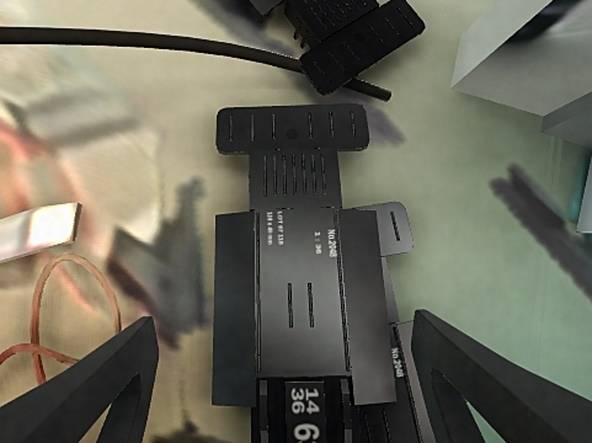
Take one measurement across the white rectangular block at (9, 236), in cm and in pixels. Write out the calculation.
Physical size ≈ 1.3 cm
Endpoints: (4, 217), (15, 258)
Size in the image = √((15 − 4)² + (258 − 217)²) = 42 px
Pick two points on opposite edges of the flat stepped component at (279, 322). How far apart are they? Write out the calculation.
Physical size ≈ 4.9 cm
Endpoints: (213, 324), (387, 321)
Size in the image = √((387 − 213)² + (324 − 321)²) = 174 px
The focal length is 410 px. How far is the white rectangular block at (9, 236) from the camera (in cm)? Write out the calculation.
Distance from the camera = focal length × physical size / size in the image = 410 × 1.3 / 42 = 12.7 cm
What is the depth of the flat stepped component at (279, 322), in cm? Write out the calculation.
Distance from the camera = focal length × physical size / size in the image = 410 × 4.9 / 174 = 11.5 cm
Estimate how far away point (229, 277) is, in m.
0.118
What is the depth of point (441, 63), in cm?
16.4
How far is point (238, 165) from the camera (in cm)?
14.7
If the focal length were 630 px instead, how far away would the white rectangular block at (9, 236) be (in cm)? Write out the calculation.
Distance from the camera = focal length × physical size / size in the image = 630 × 1.3 / 42 = 19.5 cm
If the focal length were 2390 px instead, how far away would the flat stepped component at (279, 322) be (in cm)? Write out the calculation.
Distance from the camera = focal length × physical size / size in the image = 2390 × 4.9 / 174 = 67.3 cm
